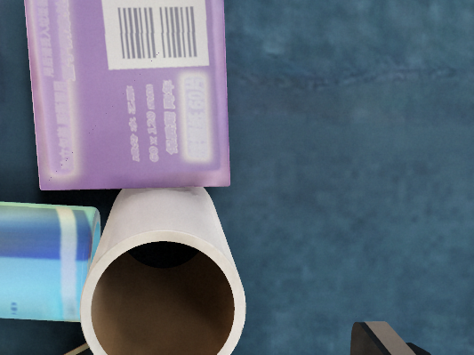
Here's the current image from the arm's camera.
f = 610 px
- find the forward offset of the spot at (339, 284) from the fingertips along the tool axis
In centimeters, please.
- 11.8cm.
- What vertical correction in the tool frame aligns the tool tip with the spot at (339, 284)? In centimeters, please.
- 2.7cm down.
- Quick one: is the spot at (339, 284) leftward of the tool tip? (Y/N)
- N.
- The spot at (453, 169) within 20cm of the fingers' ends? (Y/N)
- Y.
